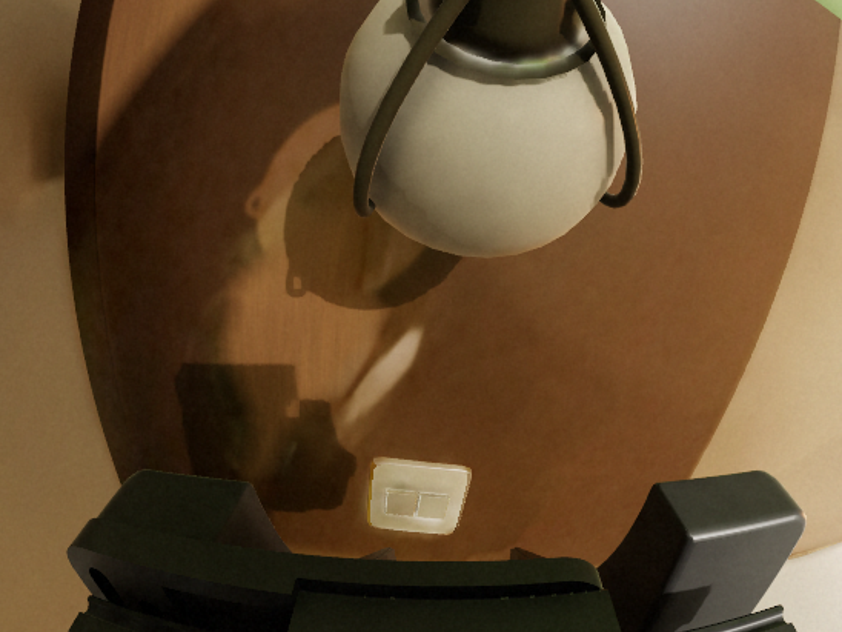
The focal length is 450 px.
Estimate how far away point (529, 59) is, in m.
0.092
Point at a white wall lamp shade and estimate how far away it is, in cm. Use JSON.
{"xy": [483, 113], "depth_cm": 10.3}
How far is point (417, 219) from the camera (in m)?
0.145
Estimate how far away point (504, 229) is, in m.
0.142
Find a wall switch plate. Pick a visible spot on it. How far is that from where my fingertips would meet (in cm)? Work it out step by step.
Where the fingertips would meet: at (452, 557), depth ≈ 14.9 cm
Wall switch plate: at (447, 478), depth ≈ 36.9 cm
Forward = object depth - fingertip depth = 36.9 - 14.9 = 22.0 cm
Right of the fingertips ≈ -1.2 cm
Down from the fingertips ≈ 3.6 cm
Straight-line distance = √(forward² + right² + down²) = √(22.0² + (-1.2)² + 3.6²) = 22.3 cm
